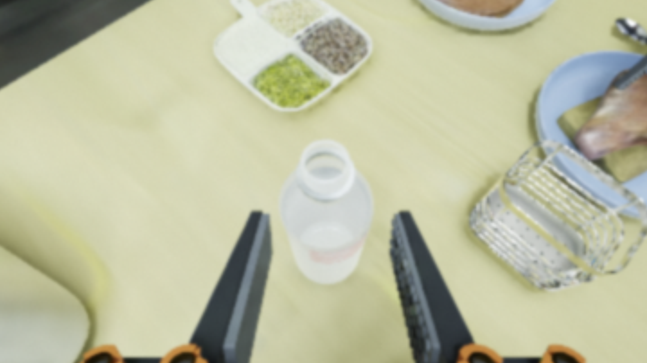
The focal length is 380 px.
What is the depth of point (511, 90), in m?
0.461
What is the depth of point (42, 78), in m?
0.469
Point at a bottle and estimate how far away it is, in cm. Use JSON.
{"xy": [333, 193], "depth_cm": 20.1}
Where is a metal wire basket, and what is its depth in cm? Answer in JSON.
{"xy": [520, 229], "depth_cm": 37.0}
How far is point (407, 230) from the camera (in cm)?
13.9
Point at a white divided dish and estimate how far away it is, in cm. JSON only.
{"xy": [335, 79], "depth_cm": 44.4}
